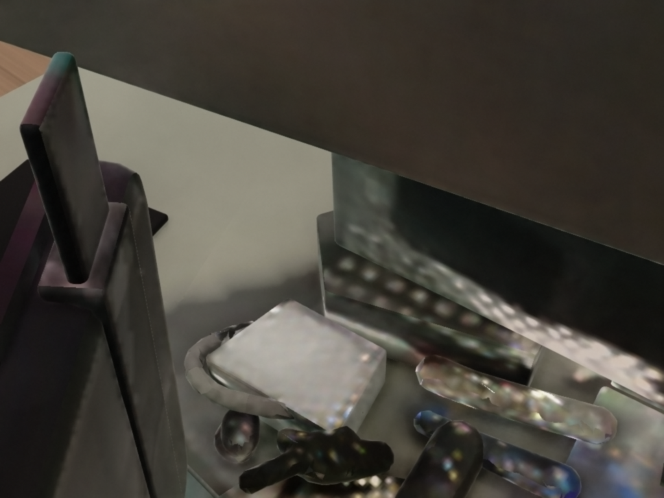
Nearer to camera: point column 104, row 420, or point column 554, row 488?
point column 104, row 420
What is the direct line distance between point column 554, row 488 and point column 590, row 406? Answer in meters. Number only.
0.063
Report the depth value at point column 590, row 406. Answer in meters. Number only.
0.476
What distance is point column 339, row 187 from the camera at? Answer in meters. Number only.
0.470
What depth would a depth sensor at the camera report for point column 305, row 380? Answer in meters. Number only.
0.480
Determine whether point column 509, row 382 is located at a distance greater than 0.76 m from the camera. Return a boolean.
False
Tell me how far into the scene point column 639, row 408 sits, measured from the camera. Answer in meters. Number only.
0.500
